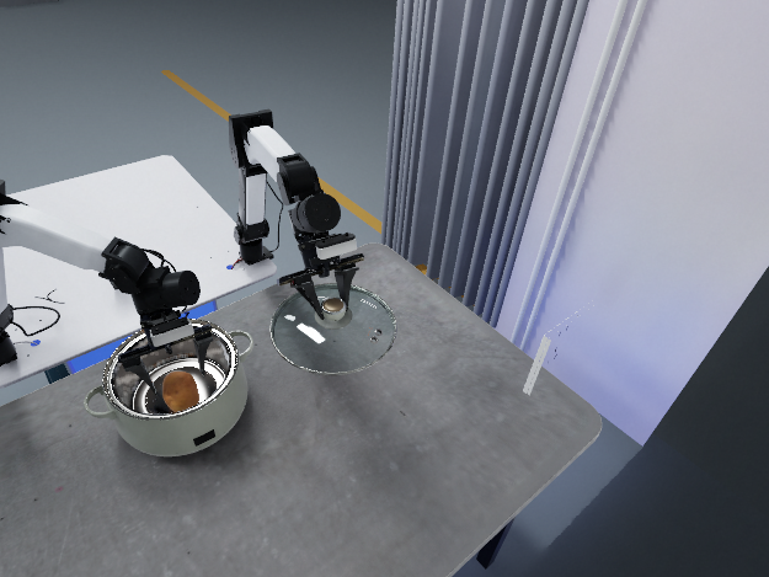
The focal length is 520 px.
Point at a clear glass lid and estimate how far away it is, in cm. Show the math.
Position in the image: (358, 335)
Endpoints: (269, 329), (397, 329)
Span in the image = 397 - 269 = 128 px
Real span ≈ 23.5 cm
Distance from the camera = focal length · real span / span in the image = 520 · 23.5 / 128 = 95.5 cm
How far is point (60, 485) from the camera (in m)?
0.918
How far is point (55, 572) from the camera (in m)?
0.812
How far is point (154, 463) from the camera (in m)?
0.957
